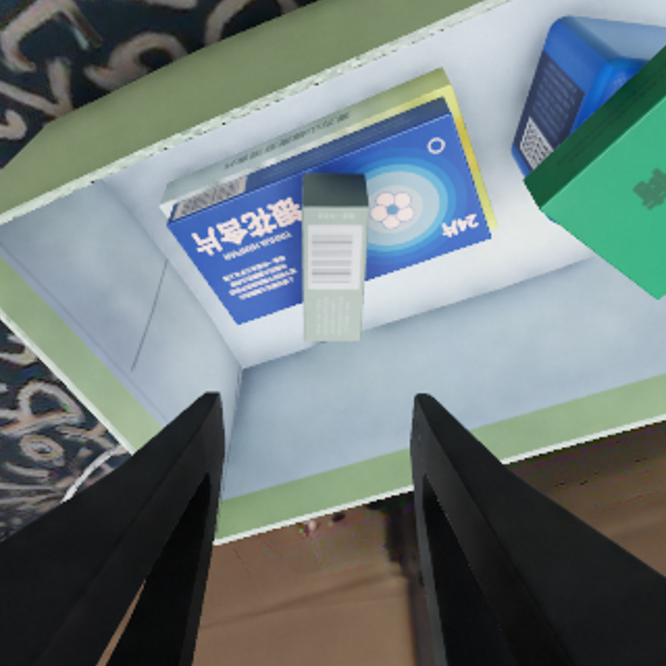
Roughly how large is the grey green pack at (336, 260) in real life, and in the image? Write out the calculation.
Real size ≈ 6.3 cm
Opposite edges: (336, 172), (336, 341)
Size in pixels = 341 − 172 = 169 px
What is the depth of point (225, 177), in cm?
22.6
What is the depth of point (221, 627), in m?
0.301
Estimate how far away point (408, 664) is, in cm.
25.3
